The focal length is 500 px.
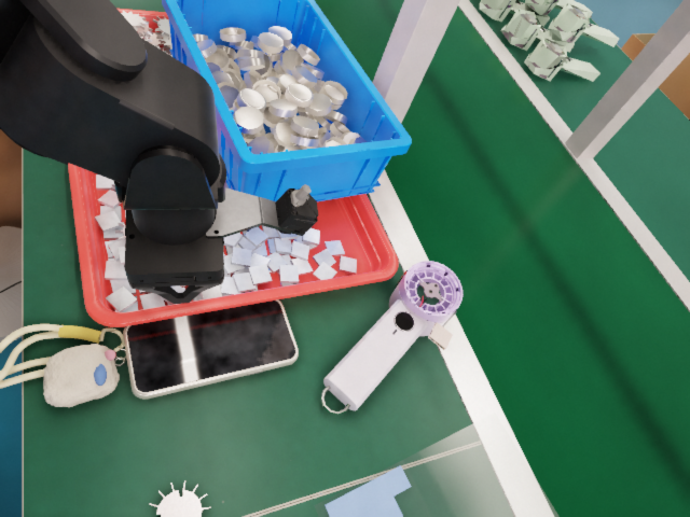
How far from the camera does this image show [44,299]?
456mm

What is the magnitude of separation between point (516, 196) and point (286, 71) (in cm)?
38.3

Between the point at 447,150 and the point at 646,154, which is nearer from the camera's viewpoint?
the point at 447,150

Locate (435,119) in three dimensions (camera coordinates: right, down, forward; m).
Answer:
(0.146, -0.227, 0.813)

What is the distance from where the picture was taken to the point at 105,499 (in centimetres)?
38.1

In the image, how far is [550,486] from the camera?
49.6cm

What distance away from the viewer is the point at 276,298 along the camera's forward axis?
498mm

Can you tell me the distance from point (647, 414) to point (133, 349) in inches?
22.36

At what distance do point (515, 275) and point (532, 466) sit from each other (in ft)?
0.804

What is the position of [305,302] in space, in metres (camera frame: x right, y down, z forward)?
(-0.042, 0.047, 0.536)

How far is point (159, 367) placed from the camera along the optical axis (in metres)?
0.439

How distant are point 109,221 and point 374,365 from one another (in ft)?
1.000

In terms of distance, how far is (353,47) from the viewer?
86.8cm

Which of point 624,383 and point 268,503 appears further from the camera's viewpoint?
point 624,383

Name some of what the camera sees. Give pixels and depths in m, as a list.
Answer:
- white plush charm (74, 379): 0.395 m
- spiked disc (191, 509): 0.389 m
- square slab (105, 219): 0.510 m
- metal cap (301, 94): 0.568 m
- handheld fan (378, 350): 0.489 m

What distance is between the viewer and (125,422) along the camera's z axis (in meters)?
0.416

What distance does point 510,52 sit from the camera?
1.033 metres

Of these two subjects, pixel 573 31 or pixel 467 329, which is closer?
pixel 467 329
